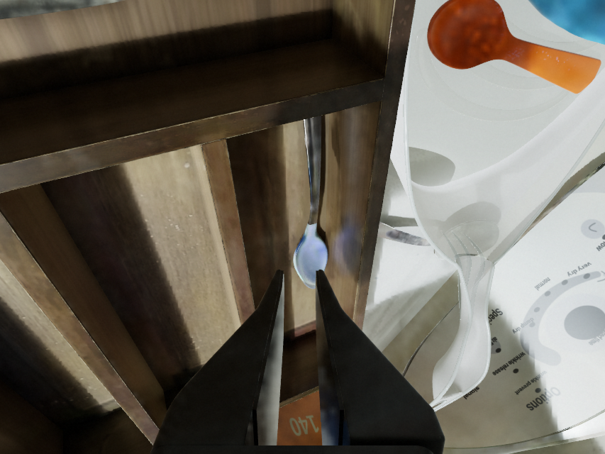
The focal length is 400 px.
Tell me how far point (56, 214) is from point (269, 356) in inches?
4.77

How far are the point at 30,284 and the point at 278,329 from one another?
0.292 ft

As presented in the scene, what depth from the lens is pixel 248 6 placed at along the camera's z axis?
15.2cm

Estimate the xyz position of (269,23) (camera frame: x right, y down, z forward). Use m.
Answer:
(-0.013, -0.081, 0.159)

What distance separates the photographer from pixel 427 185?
0.279m

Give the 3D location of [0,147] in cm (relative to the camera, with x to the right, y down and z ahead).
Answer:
(-8.9, -2.3, 11.8)

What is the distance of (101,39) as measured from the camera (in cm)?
14.0

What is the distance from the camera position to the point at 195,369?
0.299 m

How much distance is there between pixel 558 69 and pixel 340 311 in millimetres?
215

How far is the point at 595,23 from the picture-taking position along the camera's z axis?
0.234 meters

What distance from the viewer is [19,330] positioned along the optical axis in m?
0.208

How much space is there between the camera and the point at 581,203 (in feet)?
0.982

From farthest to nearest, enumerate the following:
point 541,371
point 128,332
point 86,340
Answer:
1. point 541,371
2. point 128,332
3. point 86,340

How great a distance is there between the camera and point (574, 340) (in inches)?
12.52

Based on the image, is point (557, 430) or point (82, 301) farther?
point (557, 430)

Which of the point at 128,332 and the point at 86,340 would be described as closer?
the point at 86,340

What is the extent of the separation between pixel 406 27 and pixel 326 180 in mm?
102
